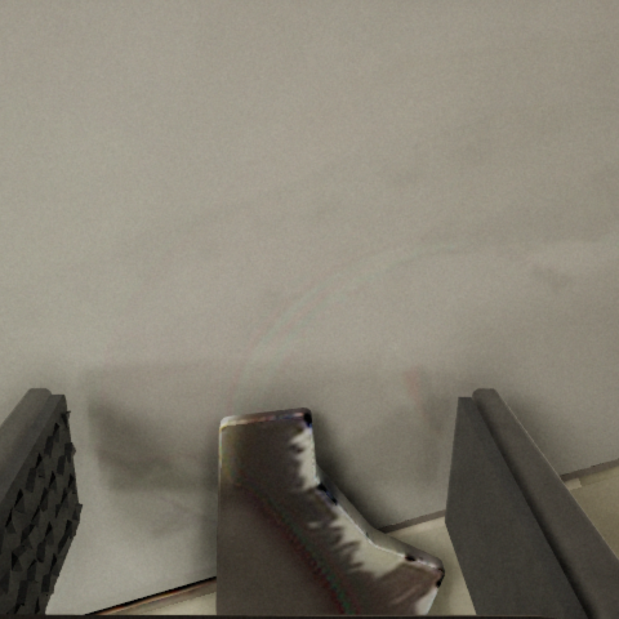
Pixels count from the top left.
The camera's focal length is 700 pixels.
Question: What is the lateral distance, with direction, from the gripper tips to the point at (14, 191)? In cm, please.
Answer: Left 3.7 centimetres

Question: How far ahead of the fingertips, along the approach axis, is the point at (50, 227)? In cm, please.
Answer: About 0.6 centimetres

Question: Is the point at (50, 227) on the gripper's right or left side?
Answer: Left

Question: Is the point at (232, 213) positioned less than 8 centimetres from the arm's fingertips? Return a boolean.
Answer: True

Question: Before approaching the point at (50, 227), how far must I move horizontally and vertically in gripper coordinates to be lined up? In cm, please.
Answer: Left 3.2 centimetres, then up 3.8 centimetres

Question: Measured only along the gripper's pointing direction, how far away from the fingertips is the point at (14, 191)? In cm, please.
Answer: About 0.5 centimetres

